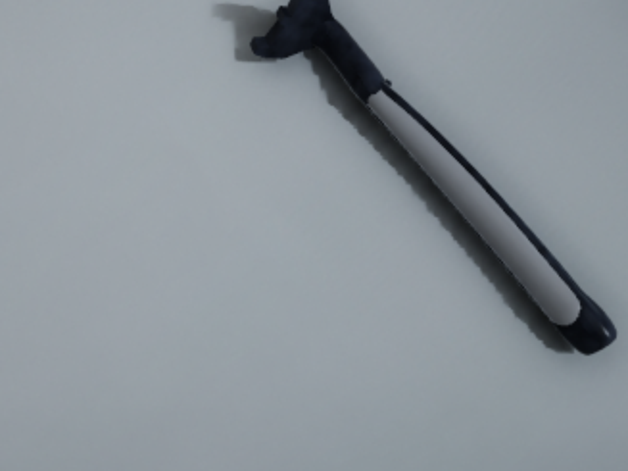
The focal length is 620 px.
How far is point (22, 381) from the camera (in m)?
0.15
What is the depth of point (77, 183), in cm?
15.8
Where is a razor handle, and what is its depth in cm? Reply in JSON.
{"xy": [513, 241], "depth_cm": 14.5}
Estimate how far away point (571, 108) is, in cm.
16.3
